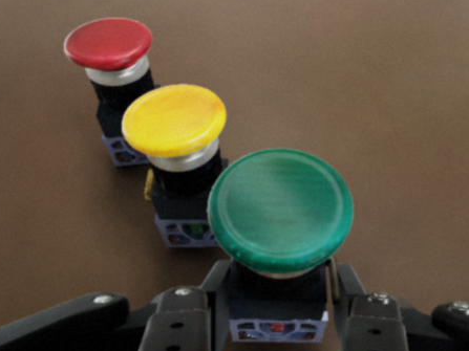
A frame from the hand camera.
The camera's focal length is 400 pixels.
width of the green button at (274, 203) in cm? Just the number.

3.0

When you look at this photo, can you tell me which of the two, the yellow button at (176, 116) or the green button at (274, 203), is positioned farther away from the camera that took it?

yellow button

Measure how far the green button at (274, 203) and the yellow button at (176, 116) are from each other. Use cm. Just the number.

6.3

